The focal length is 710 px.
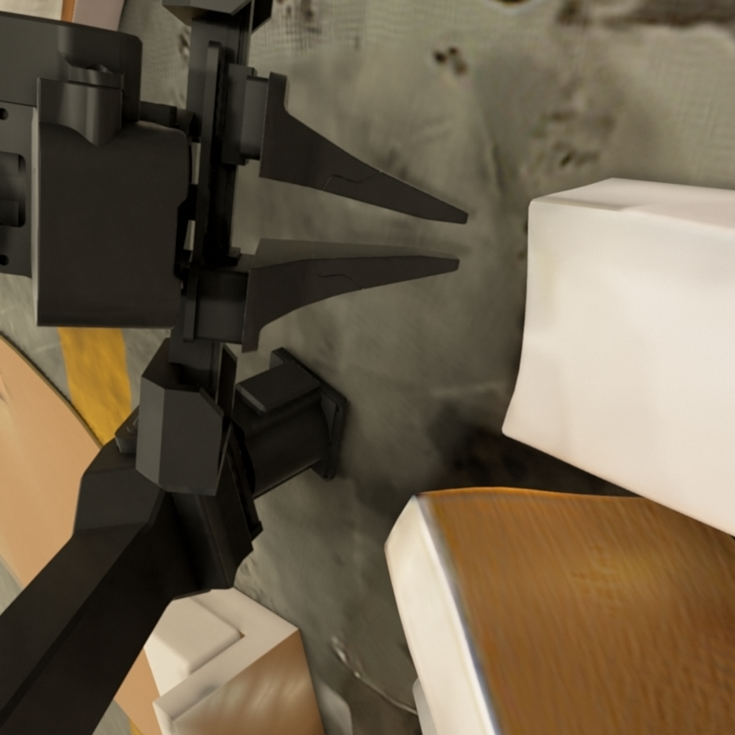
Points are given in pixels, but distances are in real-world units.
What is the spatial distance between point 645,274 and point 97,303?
147 mm

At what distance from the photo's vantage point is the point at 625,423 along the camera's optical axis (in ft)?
0.742

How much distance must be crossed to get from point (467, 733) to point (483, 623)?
0.091 feet

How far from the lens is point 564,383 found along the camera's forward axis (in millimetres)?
237

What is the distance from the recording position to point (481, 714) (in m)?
0.179

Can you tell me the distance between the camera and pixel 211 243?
0.235 meters

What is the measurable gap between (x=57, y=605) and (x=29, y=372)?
2.077 feet

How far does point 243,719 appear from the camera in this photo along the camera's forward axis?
53.0cm

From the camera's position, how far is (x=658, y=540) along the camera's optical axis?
24.5 cm

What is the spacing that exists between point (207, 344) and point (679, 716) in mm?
180

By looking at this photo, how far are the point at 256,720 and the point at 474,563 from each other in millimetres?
402

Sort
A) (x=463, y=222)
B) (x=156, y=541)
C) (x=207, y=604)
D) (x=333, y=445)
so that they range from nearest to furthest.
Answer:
(x=463, y=222)
(x=156, y=541)
(x=333, y=445)
(x=207, y=604)

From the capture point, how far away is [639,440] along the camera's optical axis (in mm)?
224

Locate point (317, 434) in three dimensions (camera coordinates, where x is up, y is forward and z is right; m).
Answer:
(-0.039, 0.409, -0.029)

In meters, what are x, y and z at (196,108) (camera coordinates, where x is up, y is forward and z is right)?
(0.080, 0.221, -0.053)

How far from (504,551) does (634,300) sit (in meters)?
0.085

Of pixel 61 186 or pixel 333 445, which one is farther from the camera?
pixel 333 445

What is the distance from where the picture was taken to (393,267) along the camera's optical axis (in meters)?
0.238

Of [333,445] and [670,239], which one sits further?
[333,445]

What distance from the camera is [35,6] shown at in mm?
415

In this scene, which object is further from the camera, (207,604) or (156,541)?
(207,604)

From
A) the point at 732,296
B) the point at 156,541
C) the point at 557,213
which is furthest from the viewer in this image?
the point at 156,541

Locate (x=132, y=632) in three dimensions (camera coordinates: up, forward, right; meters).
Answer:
(-0.100, 0.271, -0.089)
